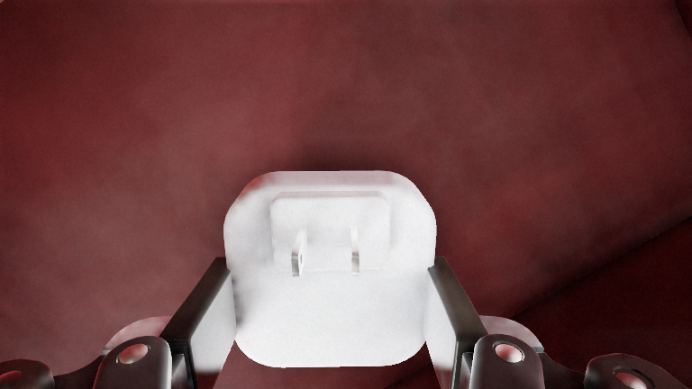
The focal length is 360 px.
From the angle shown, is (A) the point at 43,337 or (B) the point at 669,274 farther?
(A) the point at 43,337

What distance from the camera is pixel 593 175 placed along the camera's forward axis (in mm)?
136

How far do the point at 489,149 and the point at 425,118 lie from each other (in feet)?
0.089

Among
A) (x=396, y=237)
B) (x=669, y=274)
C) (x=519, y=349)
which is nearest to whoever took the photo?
(x=519, y=349)

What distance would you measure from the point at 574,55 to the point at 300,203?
113 mm

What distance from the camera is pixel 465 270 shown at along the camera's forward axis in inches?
5.62

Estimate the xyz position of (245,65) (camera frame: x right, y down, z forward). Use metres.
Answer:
(-0.036, -0.046, 0.127)

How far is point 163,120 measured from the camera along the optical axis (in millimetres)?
131

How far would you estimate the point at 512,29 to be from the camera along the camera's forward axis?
0.126 metres

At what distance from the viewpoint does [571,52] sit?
12.7 cm

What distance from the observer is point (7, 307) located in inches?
5.70

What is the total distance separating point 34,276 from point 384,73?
159mm

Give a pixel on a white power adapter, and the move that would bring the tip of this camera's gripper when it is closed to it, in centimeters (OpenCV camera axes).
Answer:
(286, 239), offset (-1.1, -1.6, -2.5)

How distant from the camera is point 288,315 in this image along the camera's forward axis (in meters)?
0.105

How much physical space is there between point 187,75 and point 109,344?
0.300ft

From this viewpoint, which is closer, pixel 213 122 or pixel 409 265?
pixel 409 265

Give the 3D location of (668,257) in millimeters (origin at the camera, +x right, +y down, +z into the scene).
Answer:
(116, 23, 129)

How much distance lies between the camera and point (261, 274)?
0.330ft
